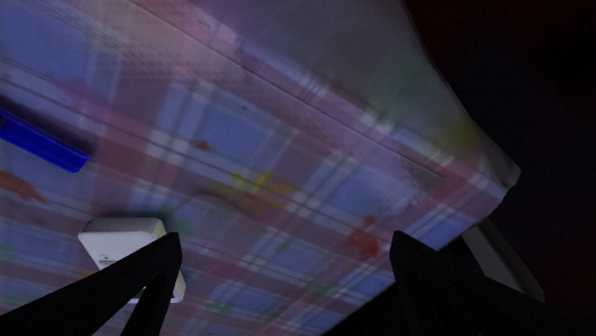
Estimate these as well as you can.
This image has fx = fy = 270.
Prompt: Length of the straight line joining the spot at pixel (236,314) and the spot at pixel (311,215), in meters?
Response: It comes to 0.201 meters.

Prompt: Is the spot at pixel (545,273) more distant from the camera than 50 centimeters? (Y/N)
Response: Y

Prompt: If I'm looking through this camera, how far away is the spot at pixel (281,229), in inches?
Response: Maybe 9.7 inches.

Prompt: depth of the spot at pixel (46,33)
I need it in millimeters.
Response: 140 millimeters from the camera.

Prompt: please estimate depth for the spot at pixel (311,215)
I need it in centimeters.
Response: Close to 23.4 centimeters.

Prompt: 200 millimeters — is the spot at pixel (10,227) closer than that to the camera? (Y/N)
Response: N

